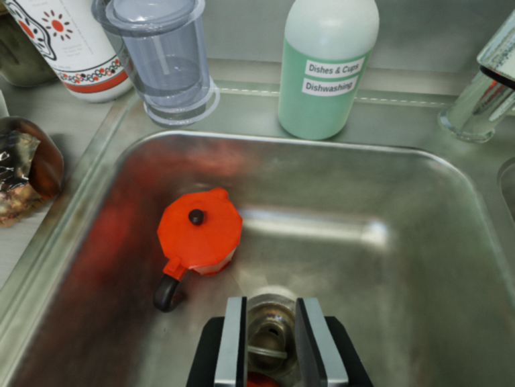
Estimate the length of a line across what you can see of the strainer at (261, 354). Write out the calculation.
Actual span ≈ 4.8 cm
Opposite edges: (251, 365), (278, 338)
Apparent span = √((278 − 251)² + (365 − 338)²) = 38 px
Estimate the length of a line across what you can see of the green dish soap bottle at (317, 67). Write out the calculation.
Actual span ≈ 7.5 cm
Opposite edges: (282, 65), (364, 71)
Apparent span = √((364 − 282)² + (71 − 65)²) = 82 px
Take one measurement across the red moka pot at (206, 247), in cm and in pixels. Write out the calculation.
Actual span ≈ 9.1 cm
Opposite edges: (162, 248), (234, 253)
Apparent span = √((234 − 162)² + (253 − 248)²) = 72 px
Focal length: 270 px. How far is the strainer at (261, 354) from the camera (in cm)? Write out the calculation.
Depth = focal length × actual span / apparent span = 270 × 4.8 / 38 = 34.1 cm
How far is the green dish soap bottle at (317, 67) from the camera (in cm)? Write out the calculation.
Depth = focal length × actual span / apparent span = 270 × 7.5 / 82 = 24.7 cm
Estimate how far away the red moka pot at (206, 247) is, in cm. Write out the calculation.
Depth = focal length × actual span / apparent span = 270 × 9.1 / 72 = 34.1 cm
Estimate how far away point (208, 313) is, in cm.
37.3
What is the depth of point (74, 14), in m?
0.264
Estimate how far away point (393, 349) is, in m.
0.344
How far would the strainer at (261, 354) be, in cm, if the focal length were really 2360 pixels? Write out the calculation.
Depth = focal length × actual span / apparent span = 2360 × 4.8 / 38 = 298.1 cm
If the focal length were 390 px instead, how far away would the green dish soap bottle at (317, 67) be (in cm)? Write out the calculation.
Depth = focal length × actual span / apparent span = 390 × 7.5 / 82 = 35.7 cm
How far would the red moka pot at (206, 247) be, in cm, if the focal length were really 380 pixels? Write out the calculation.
Depth = focal length × actual span / apparent span = 380 × 9.1 / 72 = 48.0 cm
